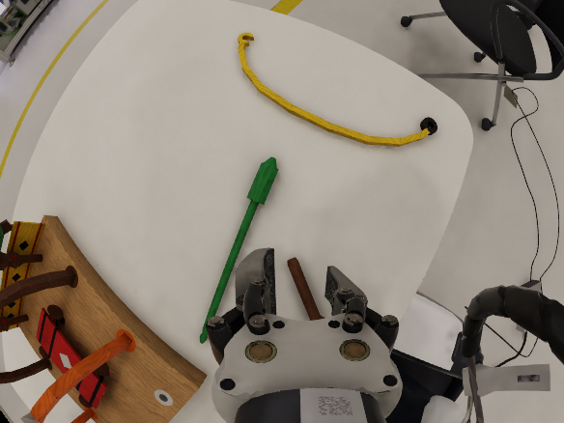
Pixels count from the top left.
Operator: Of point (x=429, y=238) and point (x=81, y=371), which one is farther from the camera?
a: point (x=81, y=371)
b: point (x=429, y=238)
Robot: b
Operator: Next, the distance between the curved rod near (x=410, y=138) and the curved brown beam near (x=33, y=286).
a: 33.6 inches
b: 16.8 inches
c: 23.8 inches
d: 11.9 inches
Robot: b
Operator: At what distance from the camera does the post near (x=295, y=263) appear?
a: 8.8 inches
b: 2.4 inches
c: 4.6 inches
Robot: a
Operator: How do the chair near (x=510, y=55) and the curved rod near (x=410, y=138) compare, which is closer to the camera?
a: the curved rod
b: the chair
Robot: a
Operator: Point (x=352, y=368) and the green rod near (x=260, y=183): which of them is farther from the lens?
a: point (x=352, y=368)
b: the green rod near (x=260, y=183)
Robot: b
